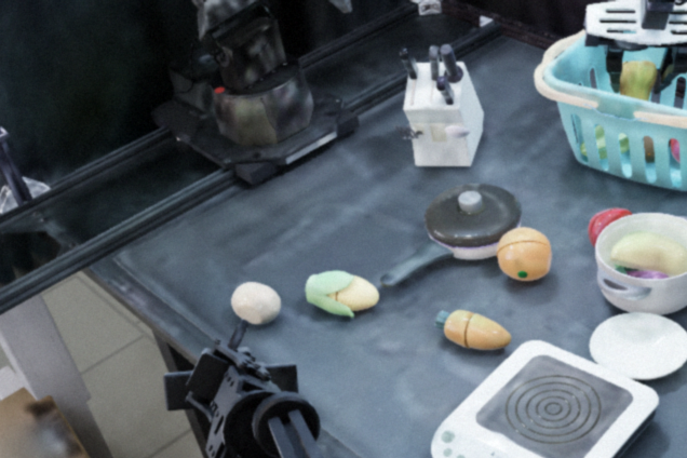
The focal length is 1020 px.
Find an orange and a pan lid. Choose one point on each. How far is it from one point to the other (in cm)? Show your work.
Orange: pixel (513, 248), depth ≈ 110.4 cm
Pan lid: pixel (487, 221), depth ≈ 116.0 cm
Difference in the image plane ≈ 4.4 cm
Depth difference = 116.0 - 110.4 = 5.6 cm
Distance = sqrt(difference in the image plane^2 + depth difference^2) = sqrt(4.4^2 + 5.6^2) = 7.1 cm
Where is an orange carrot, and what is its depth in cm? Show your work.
Position in the image: (495, 336)
Edges: (435, 321), (510, 340)
Size in the image = sqrt((510 - 435)^2 + (340 - 321)^2) = 77 px
Actual size ≈ 8.5 cm
Depth = focal length * actual size / size in the image = 1020 * 8.5 / 77 = 112.6 cm
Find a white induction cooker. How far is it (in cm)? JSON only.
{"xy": [556, 404], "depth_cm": 95.3}
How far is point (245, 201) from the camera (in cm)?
133.4
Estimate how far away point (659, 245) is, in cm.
106.5
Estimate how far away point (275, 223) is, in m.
1.289
